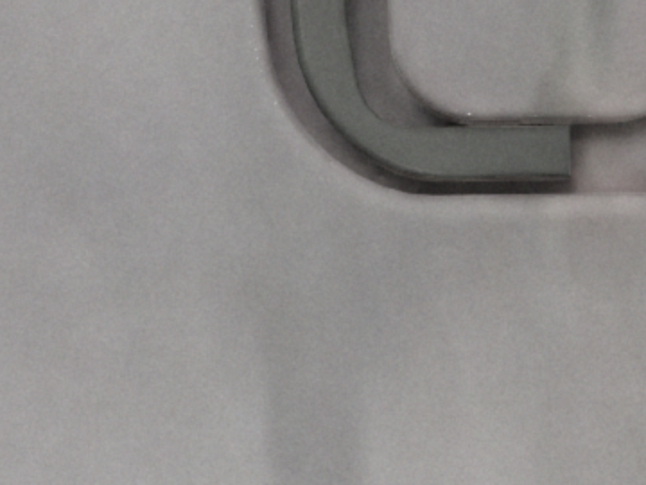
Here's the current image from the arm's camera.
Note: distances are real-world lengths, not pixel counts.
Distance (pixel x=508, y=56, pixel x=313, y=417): 66 millimeters
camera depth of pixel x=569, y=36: 199 millimeters
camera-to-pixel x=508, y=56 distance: 200 millimeters
